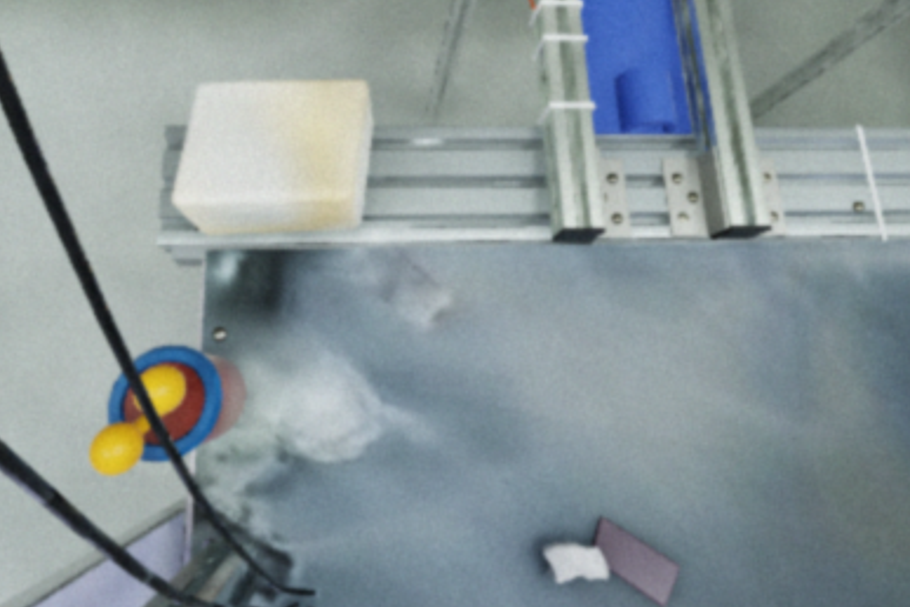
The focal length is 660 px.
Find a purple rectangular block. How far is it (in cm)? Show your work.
Location: (640, 563)
Edge pixels: (593, 536), (672, 586)
Size in the image = sqrt((672 - 593)^2 + (586 - 536)^2) = 93 px
Real size: about 5.8 cm
Depth = focal length * real size / size in the image = 660 * 5.8 / 93 = 41.2 cm
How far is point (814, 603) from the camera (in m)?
0.430
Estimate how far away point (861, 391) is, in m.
0.470
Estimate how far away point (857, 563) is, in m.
0.439
